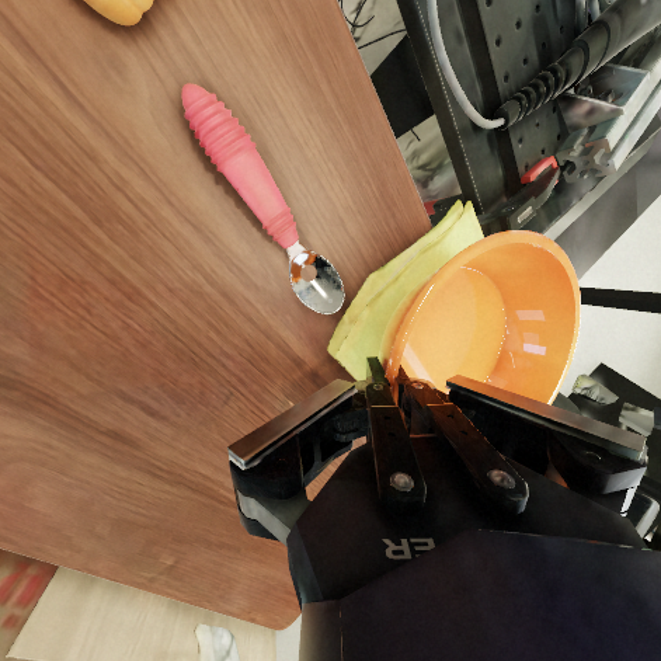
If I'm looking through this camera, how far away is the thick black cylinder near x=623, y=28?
213 mm.
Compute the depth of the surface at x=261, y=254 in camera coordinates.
165 mm.
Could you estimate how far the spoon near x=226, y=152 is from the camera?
134 mm.
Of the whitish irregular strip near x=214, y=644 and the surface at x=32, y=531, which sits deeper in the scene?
The whitish irregular strip near x=214, y=644.
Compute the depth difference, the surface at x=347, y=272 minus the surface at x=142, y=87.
65 mm.
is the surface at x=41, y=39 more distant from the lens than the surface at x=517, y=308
No.
